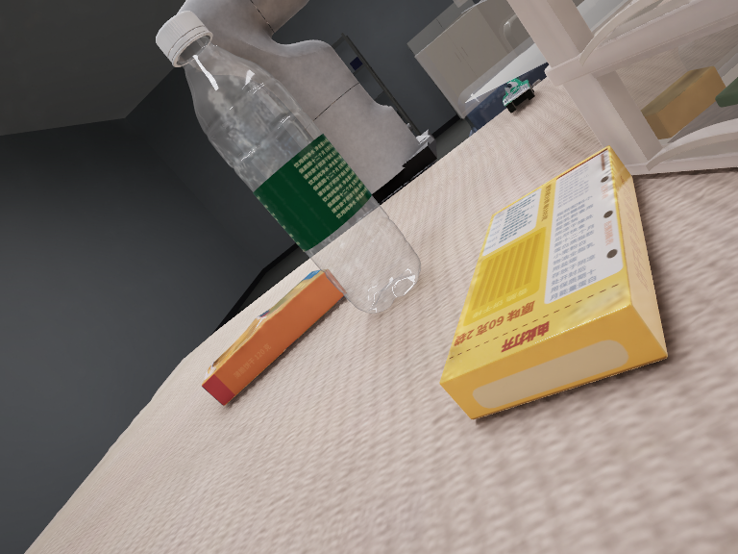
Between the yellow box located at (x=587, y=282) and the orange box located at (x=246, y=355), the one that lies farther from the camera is the orange box.
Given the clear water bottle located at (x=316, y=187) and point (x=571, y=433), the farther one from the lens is the clear water bottle located at (x=316, y=187).
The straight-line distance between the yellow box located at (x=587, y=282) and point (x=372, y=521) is 11.4 cm.
